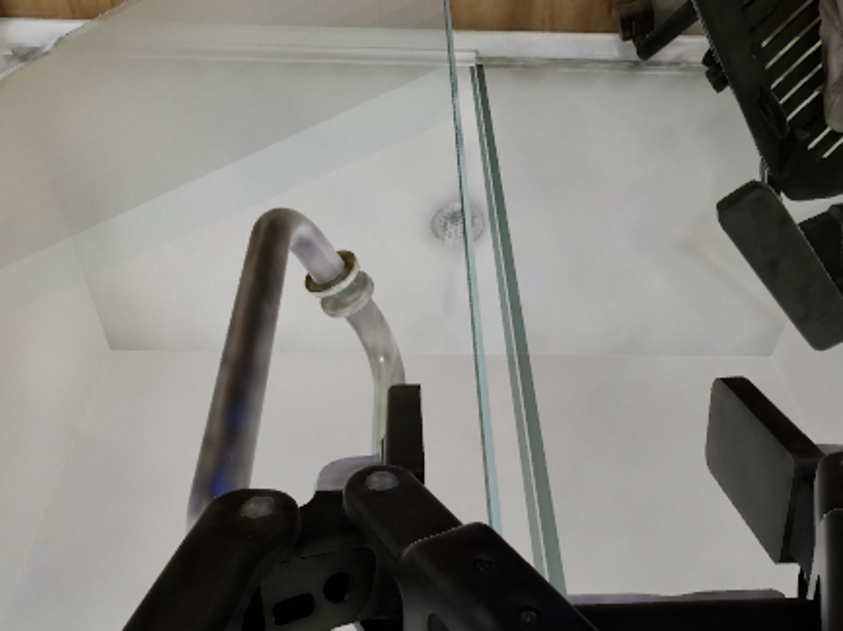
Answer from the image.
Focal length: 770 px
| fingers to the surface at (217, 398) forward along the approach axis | 95mm |
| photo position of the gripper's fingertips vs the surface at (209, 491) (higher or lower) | higher |
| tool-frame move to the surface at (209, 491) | 97mm to the left, then 53mm down, then 57mm forward |
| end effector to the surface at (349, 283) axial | 228mm |
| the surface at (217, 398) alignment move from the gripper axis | 102mm to the left, then 38mm down |
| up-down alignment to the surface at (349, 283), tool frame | 35mm down |
